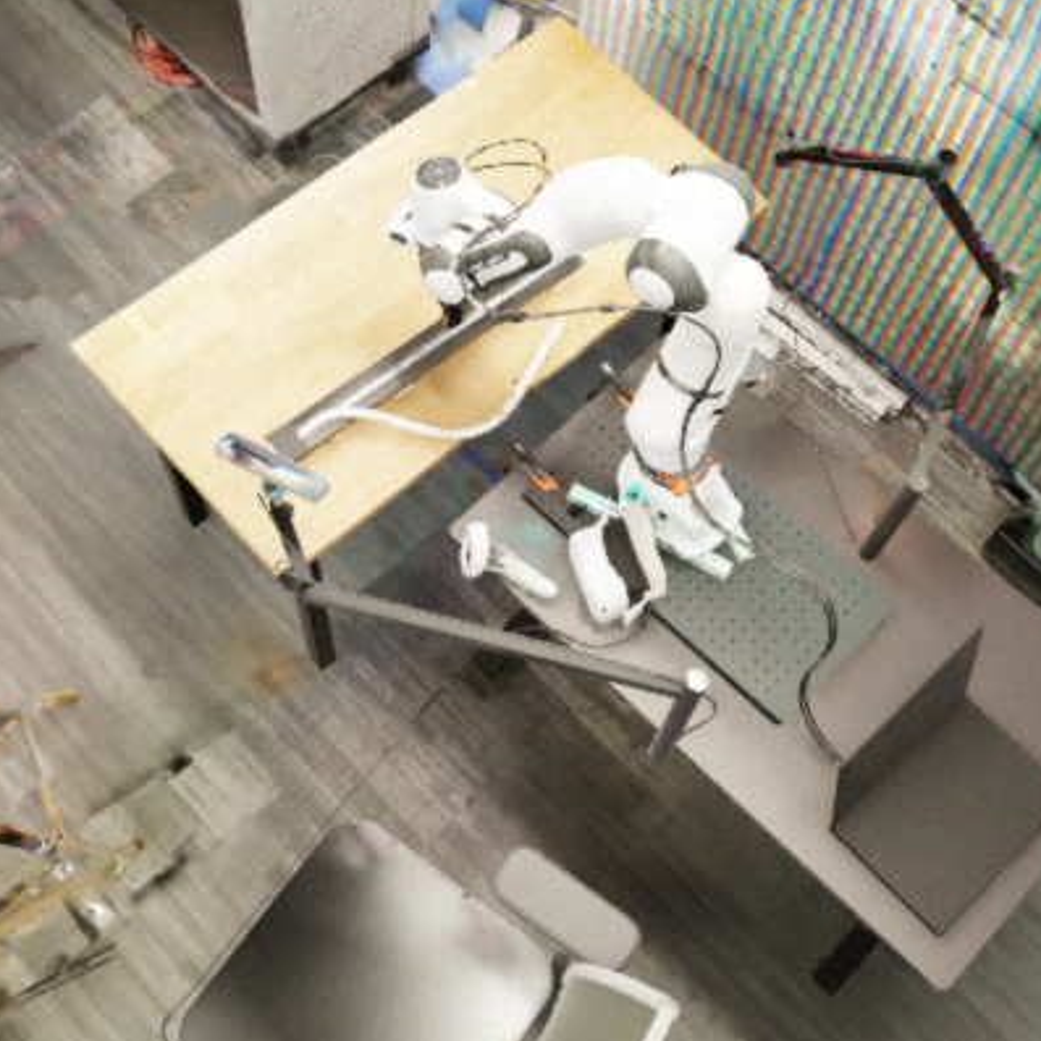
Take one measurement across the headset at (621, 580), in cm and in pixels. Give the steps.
True size ≈ 18.7 cm
Endpoints: (603, 512), (632, 618)
Size in the image = √((632 - 603)² + (618 - 512)²) = 110 px
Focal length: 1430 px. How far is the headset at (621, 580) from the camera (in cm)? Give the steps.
Depth = focal length × true size / size in the image = 1430 × 18.7 / 110 = 243.1 cm
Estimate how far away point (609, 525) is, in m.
2.38
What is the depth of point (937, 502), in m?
3.39
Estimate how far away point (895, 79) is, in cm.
276.7
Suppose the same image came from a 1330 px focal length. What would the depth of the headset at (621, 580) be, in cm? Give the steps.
Depth = focal length × true size / size in the image = 1330 × 18.7 / 110 = 226.1 cm
